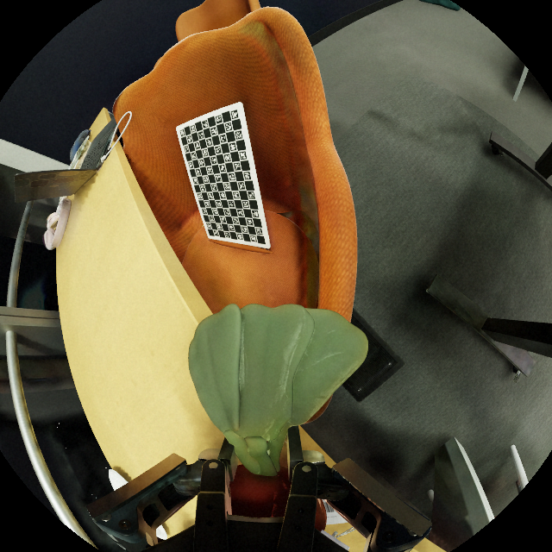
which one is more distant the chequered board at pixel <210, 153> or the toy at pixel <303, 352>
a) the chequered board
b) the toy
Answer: a)
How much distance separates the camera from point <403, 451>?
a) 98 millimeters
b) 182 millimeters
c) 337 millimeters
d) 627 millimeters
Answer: d)
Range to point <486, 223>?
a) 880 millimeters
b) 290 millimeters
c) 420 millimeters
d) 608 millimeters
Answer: d)
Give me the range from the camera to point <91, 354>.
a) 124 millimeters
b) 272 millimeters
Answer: b)
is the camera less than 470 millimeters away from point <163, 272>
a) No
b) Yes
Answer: b)
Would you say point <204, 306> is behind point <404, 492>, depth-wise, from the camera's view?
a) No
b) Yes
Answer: a)
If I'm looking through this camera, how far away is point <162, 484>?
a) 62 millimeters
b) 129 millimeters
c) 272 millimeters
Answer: a)
